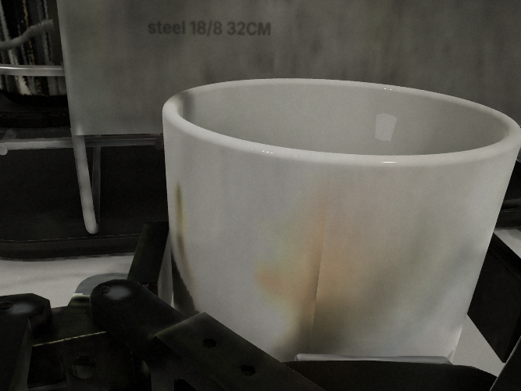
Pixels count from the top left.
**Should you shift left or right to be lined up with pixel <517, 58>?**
Right.

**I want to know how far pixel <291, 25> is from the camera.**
9.1 inches.

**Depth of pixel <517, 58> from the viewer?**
10.2 inches.

